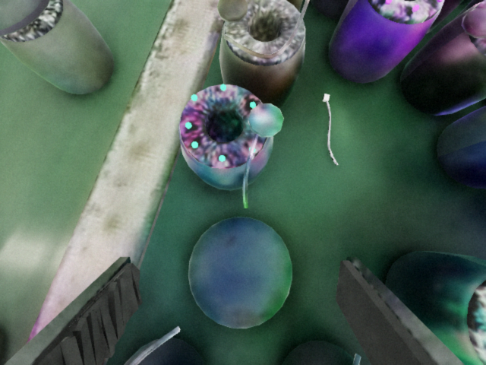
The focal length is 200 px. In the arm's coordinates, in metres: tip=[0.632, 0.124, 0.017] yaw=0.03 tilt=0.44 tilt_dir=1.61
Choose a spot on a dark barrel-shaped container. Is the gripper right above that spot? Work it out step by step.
Dark barrel-shaped container: pixel (221, 125)
Where the gripper would land: (239, 265)
Error right in the image: about -0.010 m
Error up in the image: about 0.071 m
Image right, in the arm's axes = (cos(yaw), sin(yaw)) = (cos(0.03), sin(0.03)) = (1.000, 0.030)
Image up, in the arm's axes = (-sin(yaw), cos(yaw)) = (-0.030, 1.000)
Move = error right * image right + error up * image up = -0.010 * (1.000, 0.030) + 0.071 * (-0.030, 1.000) = (-0.012, 0.071) m
Goal = tip + move = (0.632, 0.124) + (-0.012, 0.071) = (0.620, 0.195) m
Distance to move = sqrt((-0.012)^2 + 0.071^2) = 0.072 m
Lined up (within 0.02 m)? 0.072 >= 0.02, so no
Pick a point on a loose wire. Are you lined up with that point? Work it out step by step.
Loose wire: pixel (326, 99)
Where the gripper would land: (239, 265)
Error right in the image: about 0.062 m
Error up in the image: about 0.109 m
Image right, in the arm's axes = (cos(yaw), sin(yaw)) = (cos(0.03), sin(0.03)) = (1.000, 0.030)
Image up, in the arm's axes = (-sin(yaw), cos(yaw)) = (-0.030, 1.000)
Move = error right * image right + error up * image up = 0.062 * (1.000, 0.030) + 0.109 * (-0.030, 1.000) = (0.059, 0.111) m
Goal = tip + move = (0.632, 0.124) + (0.059, 0.111) = (0.691, 0.235) m
Distance to move = sqrt(0.059^2 + 0.111^2) = 0.126 m
Lined up (within 0.02 m)? 0.126 >= 0.02, so no
